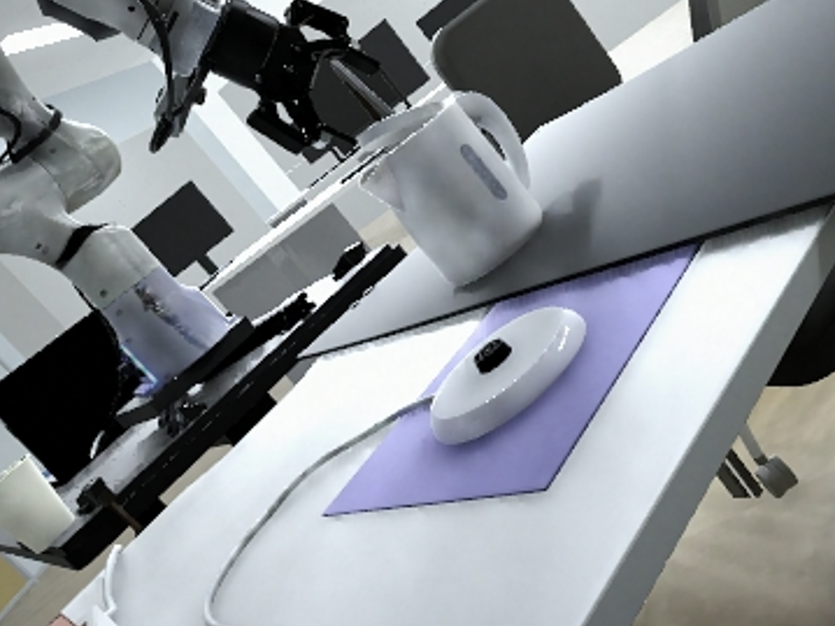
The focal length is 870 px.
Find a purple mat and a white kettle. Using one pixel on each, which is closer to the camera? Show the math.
Purple mat: pixel (603, 296), depth ≈ 65.5 cm
White kettle: pixel (466, 180), depth ≈ 87.7 cm
Comparison: 65.5 < 87.7
Closer: purple mat
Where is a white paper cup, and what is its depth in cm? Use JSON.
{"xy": [17, 503], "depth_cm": 110.3}
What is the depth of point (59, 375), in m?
1.74
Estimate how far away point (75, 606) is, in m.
0.92
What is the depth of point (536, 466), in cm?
49.9
